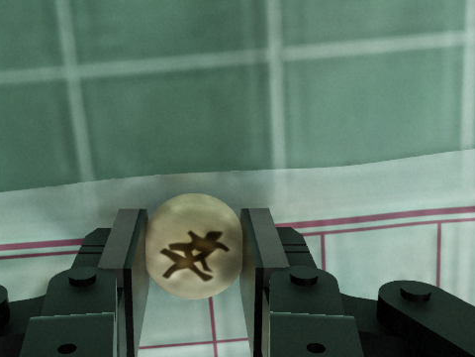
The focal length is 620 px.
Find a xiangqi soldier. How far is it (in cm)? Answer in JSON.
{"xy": [201, 223], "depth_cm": 14.7}
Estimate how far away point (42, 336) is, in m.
0.085
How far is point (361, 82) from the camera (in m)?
0.150
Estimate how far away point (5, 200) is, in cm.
15.8
